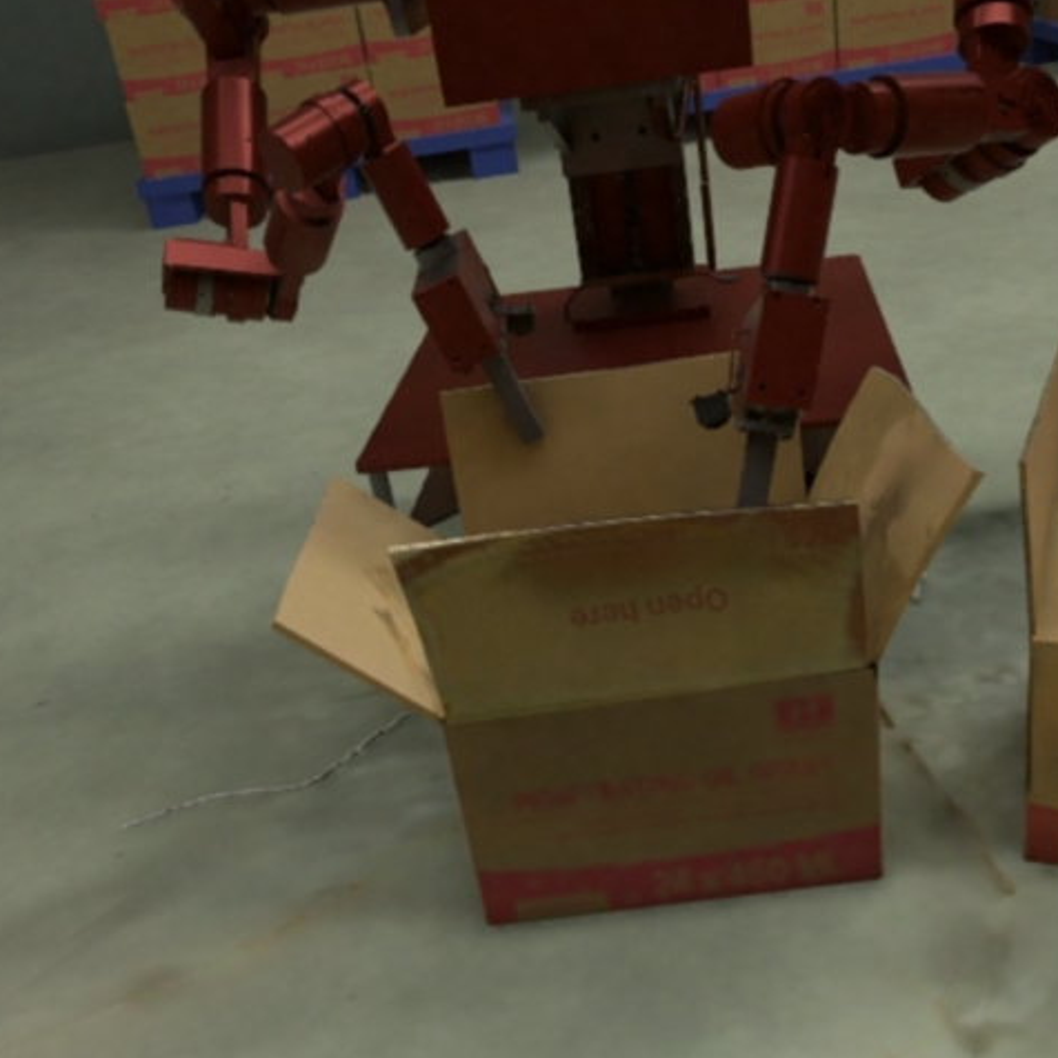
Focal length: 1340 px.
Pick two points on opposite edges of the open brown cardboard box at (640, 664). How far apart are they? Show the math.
Real size ≈ 48.0 cm
Edges: (605, 369), (670, 904)
Apparent size = √((670 − 605)² + (904 − 369)²) = 539 px
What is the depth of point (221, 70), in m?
1.38
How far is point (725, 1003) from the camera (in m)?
1.01
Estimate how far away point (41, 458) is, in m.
2.29
